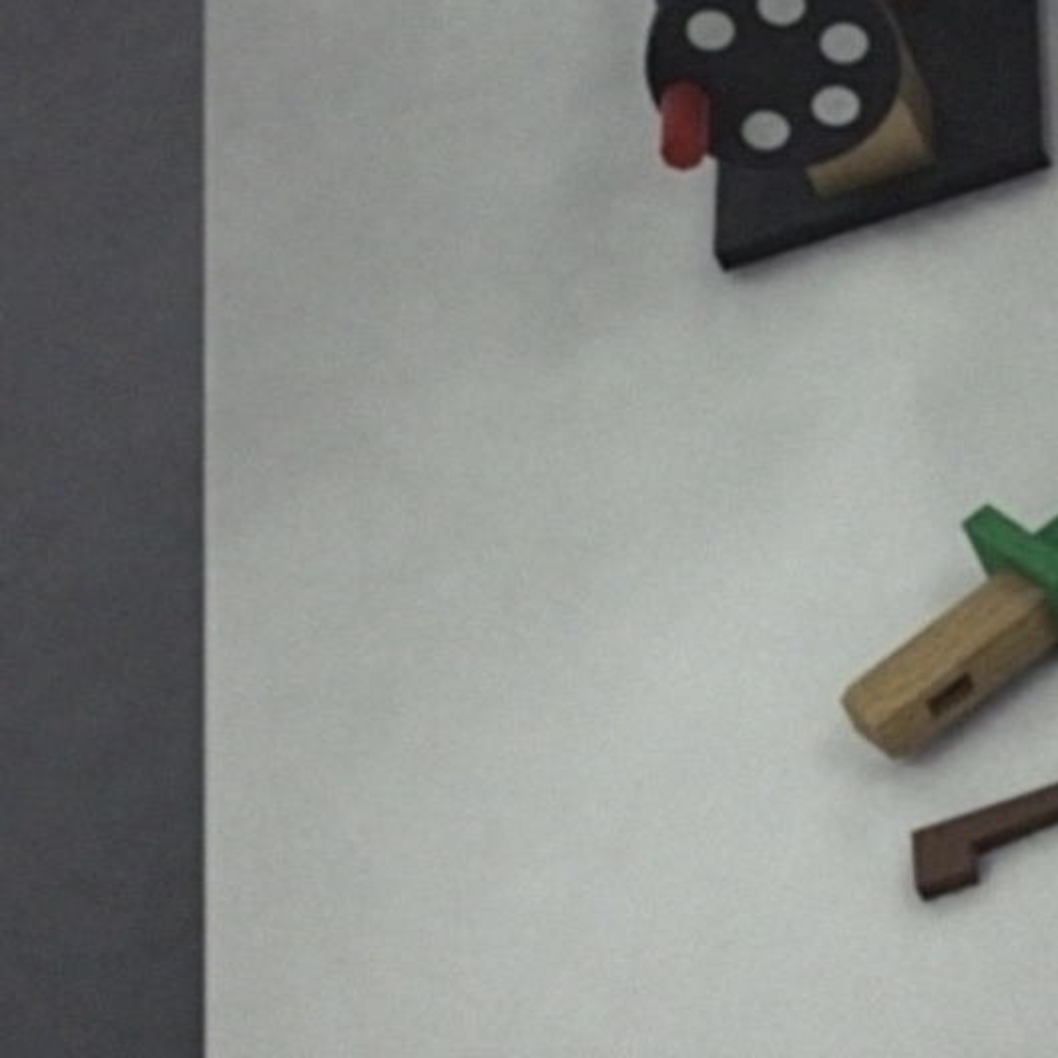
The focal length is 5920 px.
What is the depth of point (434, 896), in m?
1.97
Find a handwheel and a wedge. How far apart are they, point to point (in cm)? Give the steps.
Handwheel: at (739, 27), depth ~ 205.8 cm
Wedge: at (1028, 816), depth ~ 187.8 cm
Offset across the image ~ 28.3 cm
Depth offset = 205.8 - 187.8 = 18.0 cm
Distance = sqrt(offset across the image**2 + depth offset**2) = sqrt(28.3**2 + 18.0**2) = 33.5 cm
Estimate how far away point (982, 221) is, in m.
2.15
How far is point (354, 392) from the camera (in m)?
2.22
